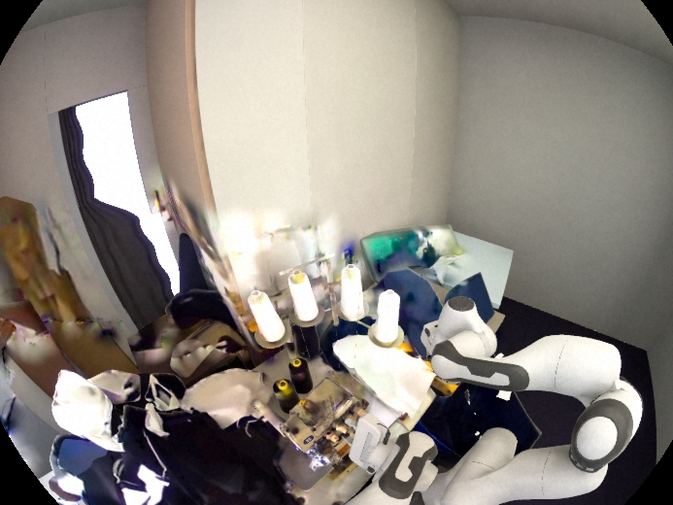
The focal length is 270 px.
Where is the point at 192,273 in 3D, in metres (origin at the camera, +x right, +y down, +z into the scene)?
(-0.868, 0.132, 1.442)

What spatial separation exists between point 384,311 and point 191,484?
79.7cm

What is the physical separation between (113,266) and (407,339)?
187.3 cm

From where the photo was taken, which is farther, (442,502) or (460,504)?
(442,502)

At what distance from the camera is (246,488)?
537 mm

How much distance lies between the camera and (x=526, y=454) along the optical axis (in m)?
0.311

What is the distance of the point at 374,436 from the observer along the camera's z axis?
56.0cm

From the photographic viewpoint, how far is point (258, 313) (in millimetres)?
780

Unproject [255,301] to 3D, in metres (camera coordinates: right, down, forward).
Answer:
(-0.243, 0.149, 0.768)

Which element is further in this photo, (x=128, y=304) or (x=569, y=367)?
(x=128, y=304)

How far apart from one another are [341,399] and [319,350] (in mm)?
446

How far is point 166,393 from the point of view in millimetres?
660

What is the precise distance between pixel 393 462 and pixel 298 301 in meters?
0.598

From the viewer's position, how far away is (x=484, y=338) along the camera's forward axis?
1.750 ft

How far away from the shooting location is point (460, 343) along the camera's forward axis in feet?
1.734

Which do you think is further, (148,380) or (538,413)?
(538,413)

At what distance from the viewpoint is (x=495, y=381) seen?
0.401 metres
